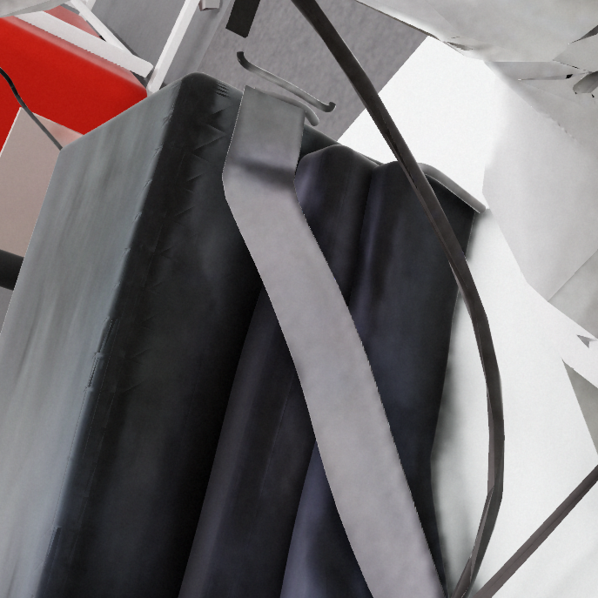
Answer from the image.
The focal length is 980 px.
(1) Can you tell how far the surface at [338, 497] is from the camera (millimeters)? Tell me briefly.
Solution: The surface at [338, 497] is at a depth of 516 mm.
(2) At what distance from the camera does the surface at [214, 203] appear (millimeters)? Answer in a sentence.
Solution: Relative to the camera, the surface at [214, 203] sits at a depth of 575 mm.
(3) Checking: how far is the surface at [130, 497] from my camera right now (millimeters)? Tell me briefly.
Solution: The depth at the surface at [130, 497] is 534 mm.
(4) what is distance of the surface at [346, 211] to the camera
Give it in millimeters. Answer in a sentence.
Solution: The distance between the lens and the surface at [346, 211] is 572 mm.
